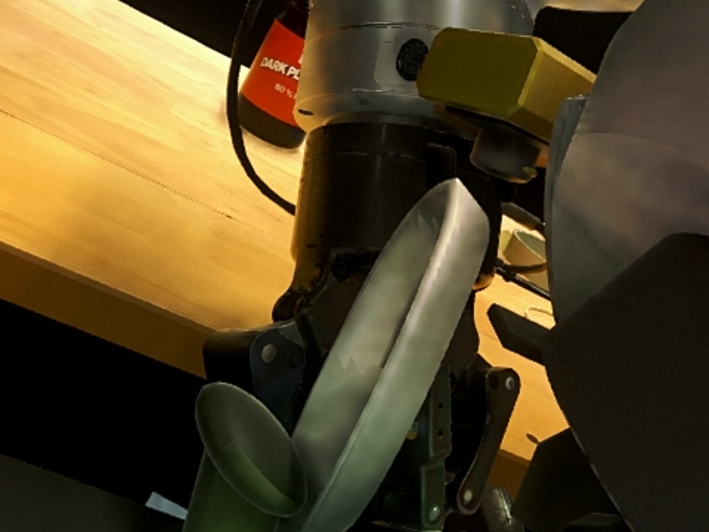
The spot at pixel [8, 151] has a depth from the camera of 43.8 cm.
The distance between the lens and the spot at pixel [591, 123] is 16.9 cm.
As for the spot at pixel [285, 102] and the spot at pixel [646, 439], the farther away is the spot at pixel [285, 102].
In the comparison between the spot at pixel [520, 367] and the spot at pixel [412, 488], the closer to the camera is the spot at pixel [412, 488].
